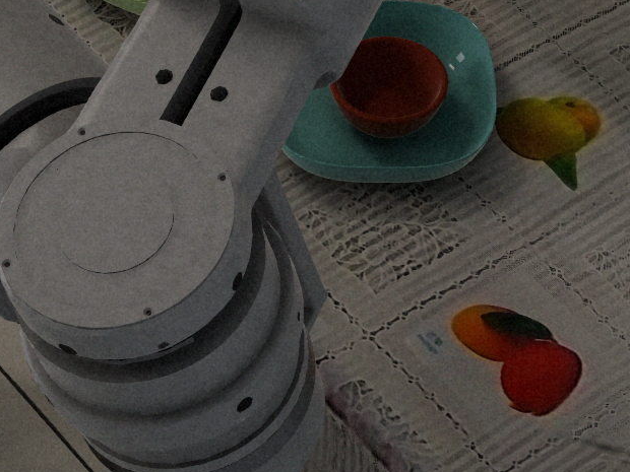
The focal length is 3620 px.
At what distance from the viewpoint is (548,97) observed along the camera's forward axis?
7.525 ft

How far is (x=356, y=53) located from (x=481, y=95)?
8.3 centimetres

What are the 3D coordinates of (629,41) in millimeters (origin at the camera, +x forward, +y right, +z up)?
(2330, 203, 126)

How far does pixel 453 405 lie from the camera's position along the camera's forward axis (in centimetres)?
212.6

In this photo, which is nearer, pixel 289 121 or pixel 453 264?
pixel 289 121

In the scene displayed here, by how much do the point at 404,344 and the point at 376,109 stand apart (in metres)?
0.19

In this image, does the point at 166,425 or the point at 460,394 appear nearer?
the point at 166,425

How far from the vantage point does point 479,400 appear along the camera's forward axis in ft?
6.99

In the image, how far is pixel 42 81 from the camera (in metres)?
1.53

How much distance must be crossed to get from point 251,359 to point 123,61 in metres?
0.13

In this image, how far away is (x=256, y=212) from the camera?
152.7 cm

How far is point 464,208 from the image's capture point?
2229 millimetres

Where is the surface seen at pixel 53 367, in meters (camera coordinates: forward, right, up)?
(1.481, -0.107, -0.054)

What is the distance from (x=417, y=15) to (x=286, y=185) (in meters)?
0.15

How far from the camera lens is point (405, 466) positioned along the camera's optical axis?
210.1 centimetres

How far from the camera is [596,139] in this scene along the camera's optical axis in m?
2.27

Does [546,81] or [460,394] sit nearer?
[460,394]
